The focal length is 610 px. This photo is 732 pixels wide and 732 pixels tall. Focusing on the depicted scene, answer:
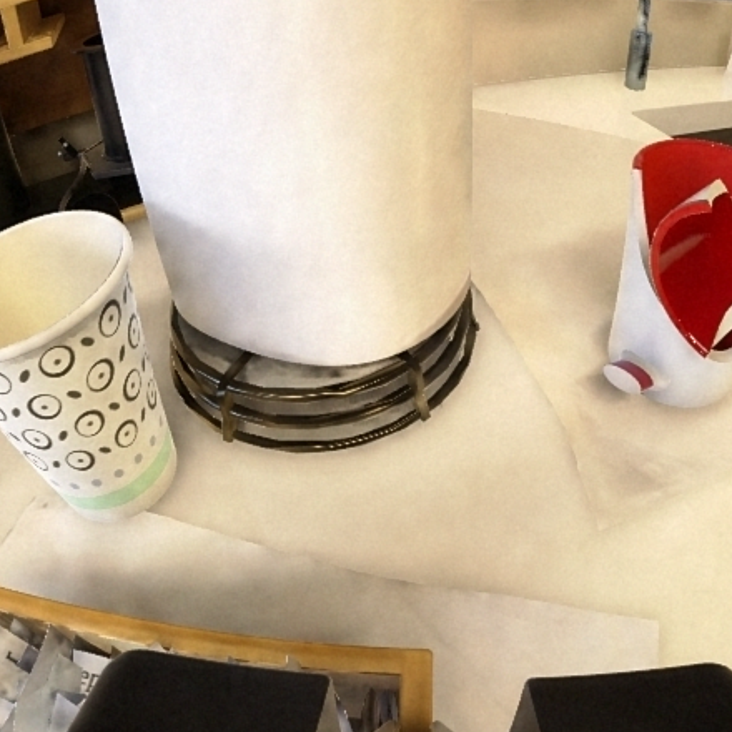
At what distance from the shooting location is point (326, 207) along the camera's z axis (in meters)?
0.20

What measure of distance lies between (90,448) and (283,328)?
9.0cm

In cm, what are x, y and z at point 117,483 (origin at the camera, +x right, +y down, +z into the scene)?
(-10.2, 4.8, 23.5)

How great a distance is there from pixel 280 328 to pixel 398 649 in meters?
0.14

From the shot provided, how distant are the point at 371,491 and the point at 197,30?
0.19m

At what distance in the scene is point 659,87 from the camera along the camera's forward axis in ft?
1.97

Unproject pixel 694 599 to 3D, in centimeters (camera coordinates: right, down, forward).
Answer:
(12.8, 9.5, 20.6)

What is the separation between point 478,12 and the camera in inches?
21.03

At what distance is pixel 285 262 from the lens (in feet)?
0.72

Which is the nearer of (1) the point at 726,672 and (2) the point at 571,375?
(1) the point at 726,672

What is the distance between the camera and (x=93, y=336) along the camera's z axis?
0.19 m

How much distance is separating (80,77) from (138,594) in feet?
1.38

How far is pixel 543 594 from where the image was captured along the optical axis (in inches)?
8.59

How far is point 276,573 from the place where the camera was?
233mm

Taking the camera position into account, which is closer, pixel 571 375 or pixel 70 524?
pixel 70 524

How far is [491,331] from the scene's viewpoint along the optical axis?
1.064 feet

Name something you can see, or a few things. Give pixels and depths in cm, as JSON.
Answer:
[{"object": "patterned paper cup", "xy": [2, 313], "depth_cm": 23.2}, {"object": "paper towel holder", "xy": [192, 355], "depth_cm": 28.1}]

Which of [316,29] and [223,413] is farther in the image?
[223,413]
